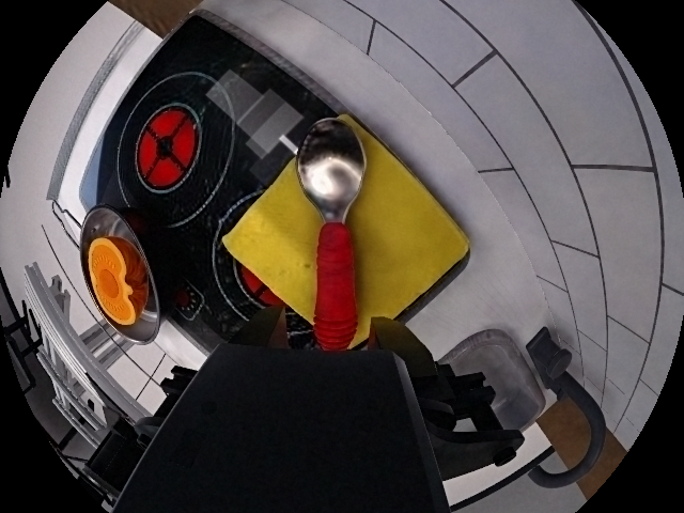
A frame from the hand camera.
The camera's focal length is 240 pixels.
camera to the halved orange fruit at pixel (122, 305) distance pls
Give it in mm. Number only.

106

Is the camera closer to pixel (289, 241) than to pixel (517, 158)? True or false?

false

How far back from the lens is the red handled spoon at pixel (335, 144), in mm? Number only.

108

